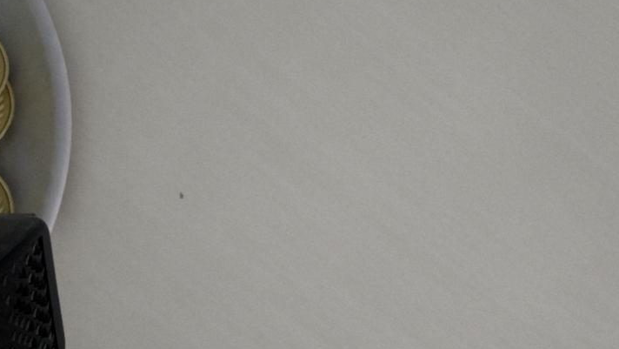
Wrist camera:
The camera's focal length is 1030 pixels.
Which is at a greater distance from the camera, point (423, 49) or point (66, 224)?
Point (423, 49) is more distant.
Which is at a greater distance from the camera, point (37, 248) or point (348, 308)?
Point (348, 308) is more distant.
Between point (263, 110) and point (423, 49), what's the distance?
I'd say 6.5 cm.
Distance from camera to point (263, 110): does it exceed 80 cm? Write 1 for yes and 0 for no.
0
Estimate the distance between the camera and point (215, 262).
Estimated at 30.5 cm.
